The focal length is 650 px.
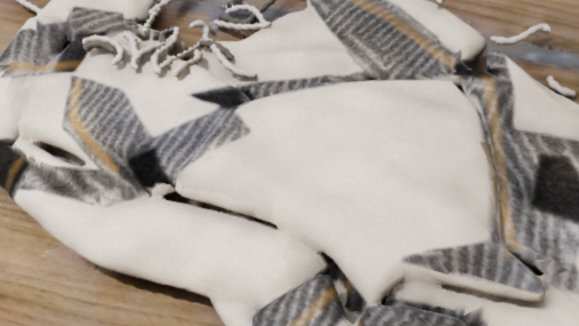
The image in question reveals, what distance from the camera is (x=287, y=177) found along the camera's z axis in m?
0.361

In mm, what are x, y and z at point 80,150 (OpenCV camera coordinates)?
(-133, -8, 409)

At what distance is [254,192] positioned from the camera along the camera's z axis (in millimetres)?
358

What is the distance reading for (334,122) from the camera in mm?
381

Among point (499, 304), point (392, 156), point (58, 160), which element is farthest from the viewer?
point (58, 160)

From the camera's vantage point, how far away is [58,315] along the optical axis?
36.8cm

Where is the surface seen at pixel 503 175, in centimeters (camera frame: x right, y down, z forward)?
(12.0, 0.7, 36.8)

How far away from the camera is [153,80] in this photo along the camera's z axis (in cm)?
44.0

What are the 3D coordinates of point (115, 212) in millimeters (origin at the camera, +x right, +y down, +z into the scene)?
(-101, 28, 374)

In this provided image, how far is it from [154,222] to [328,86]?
13.5 cm

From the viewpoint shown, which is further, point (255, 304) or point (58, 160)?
point (58, 160)

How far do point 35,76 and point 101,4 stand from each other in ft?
0.284

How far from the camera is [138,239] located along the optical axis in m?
0.361

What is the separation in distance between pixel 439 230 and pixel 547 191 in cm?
7.4

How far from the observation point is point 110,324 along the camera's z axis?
36.3cm

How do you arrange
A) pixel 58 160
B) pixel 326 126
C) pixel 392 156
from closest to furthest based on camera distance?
pixel 392 156, pixel 326 126, pixel 58 160

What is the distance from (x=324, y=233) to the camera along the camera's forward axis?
13.37 inches

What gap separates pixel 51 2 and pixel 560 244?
40.0 cm

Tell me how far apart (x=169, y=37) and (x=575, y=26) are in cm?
31.5

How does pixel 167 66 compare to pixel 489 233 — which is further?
pixel 167 66

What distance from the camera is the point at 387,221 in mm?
334

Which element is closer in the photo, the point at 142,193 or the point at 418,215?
the point at 418,215

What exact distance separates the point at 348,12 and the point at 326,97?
11.7 cm
